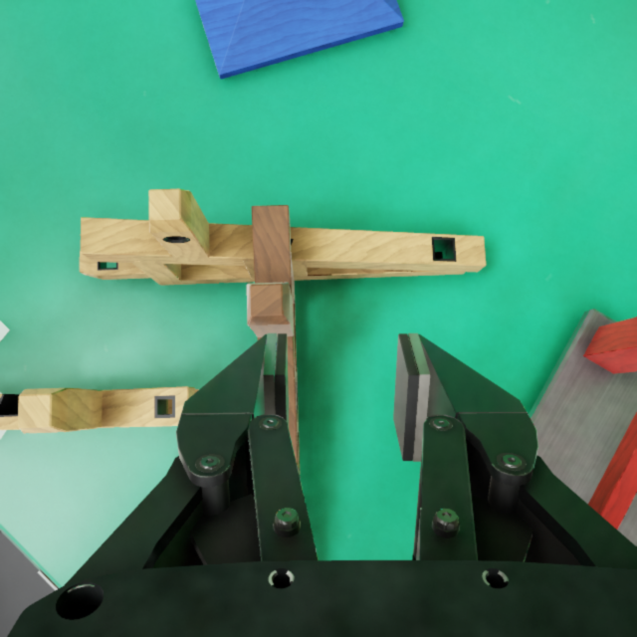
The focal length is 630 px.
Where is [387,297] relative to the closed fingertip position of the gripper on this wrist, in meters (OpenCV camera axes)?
(0.026, -0.027, 0.128)

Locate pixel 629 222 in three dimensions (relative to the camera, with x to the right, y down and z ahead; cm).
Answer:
(15.2, -4.7, 30.8)

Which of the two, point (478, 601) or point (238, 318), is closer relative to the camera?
point (478, 601)

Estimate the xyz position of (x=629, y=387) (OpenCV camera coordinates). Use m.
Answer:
(0.141, 0.031, 0.287)

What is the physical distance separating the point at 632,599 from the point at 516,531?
0.146 feet

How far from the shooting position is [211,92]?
12.36 inches

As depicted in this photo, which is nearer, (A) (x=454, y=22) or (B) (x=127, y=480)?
(B) (x=127, y=480)

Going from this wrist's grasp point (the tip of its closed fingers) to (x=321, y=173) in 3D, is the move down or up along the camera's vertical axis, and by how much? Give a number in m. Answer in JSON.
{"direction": "up", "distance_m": 0.087}

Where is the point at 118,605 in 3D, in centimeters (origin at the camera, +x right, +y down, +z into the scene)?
(-2.0, 2.9, 6.3)

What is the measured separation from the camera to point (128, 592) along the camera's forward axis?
64 millimetres

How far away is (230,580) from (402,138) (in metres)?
0.28

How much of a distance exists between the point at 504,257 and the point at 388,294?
5.9 centimetres

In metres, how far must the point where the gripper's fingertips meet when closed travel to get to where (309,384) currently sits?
0.12

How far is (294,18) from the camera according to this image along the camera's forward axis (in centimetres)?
30.3

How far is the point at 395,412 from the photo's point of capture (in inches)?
6.86

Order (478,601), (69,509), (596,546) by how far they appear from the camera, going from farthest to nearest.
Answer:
1. (69,509)
2. (596,546)
3. (478,601)

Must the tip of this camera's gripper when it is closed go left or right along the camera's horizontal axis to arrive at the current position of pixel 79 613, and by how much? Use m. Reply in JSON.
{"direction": "left", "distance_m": 0.032}

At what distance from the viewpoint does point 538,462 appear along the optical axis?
115 millimetres

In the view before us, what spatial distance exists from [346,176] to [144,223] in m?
0.11

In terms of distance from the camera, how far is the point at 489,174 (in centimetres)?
31.0

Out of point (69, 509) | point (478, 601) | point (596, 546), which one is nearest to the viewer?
point (478, 601)

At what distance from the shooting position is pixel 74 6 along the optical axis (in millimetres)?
319

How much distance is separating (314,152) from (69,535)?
0.21 metres

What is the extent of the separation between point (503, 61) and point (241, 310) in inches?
7.15

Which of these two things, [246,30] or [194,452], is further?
[246,30]

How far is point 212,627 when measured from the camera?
0.06 meters

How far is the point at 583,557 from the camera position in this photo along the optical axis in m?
0.10
